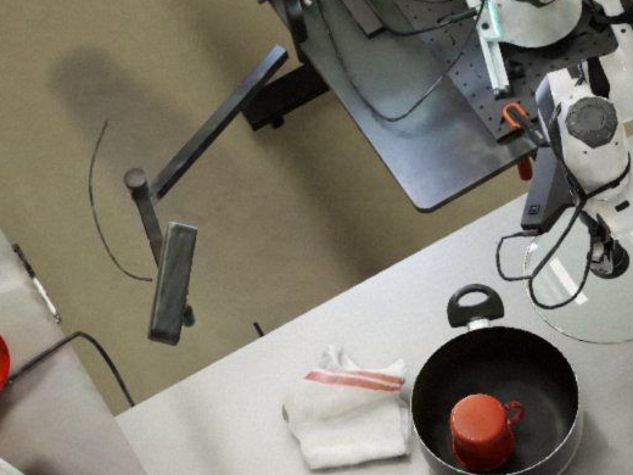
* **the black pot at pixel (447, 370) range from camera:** 457 cm
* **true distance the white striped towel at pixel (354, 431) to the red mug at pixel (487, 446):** 22 cm
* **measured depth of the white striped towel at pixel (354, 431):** 456 cm
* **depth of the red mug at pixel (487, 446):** 446 cm
